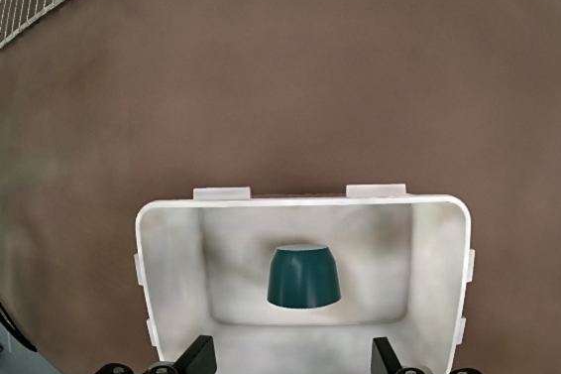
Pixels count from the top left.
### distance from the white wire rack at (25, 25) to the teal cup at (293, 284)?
About 0.510 metres.

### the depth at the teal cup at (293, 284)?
About 0.228 metres.

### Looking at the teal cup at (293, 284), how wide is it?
About 0.057 metres.

